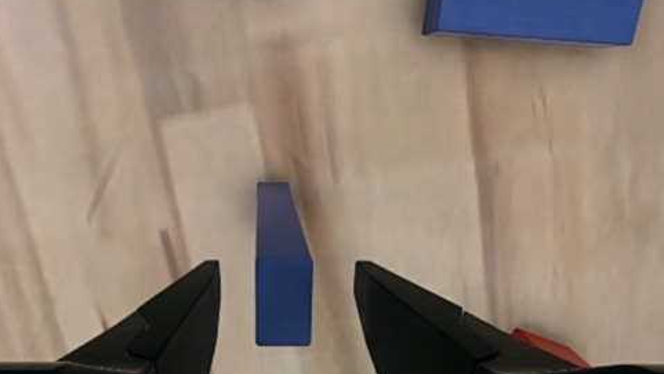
deeper of the spot at <494, 162> and the spot at <257, 333> = The spot at <494, 162>
depth order the spot at <42, 29> vs the spot at <614, 250> - farther = The spot at <614, 250>
the spot at <454, 164> camera distance = 18.1 centimeters
the spot at <233, 21> camera distance = 14.3 centimeters
est. distance the spot at <42, 29> to the spot at <454, 164> = 18.9 centimeters
